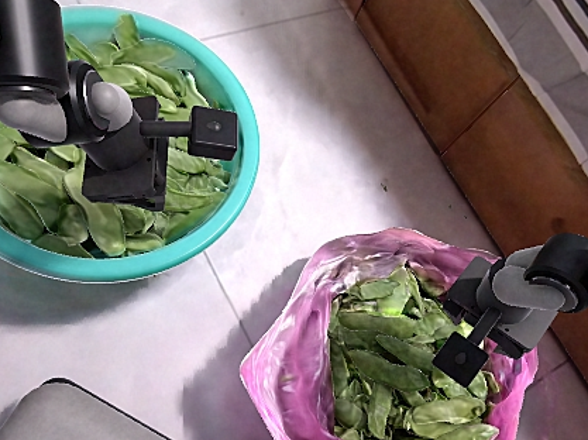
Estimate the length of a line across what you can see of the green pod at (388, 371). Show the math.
Real size: about 10.5 cm
Edge pixels: (349, 356), (426, 387)
Size in the image = sqrt((426 - 349)^2 + (387 - 356)^2) = 83 px
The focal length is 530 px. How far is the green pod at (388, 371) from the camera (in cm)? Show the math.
Distance from the camera = focal length * real size / size in the image = 530 * 10.5 / 83 = 67.0 cm
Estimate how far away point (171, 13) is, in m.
0.976
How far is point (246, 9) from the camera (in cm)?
102.5
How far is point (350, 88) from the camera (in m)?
1.014
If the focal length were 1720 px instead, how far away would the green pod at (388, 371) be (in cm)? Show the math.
Distance from the camera = focal length * real size / size in the image = 1720 * 10.5 / 83 = 217.6 cm
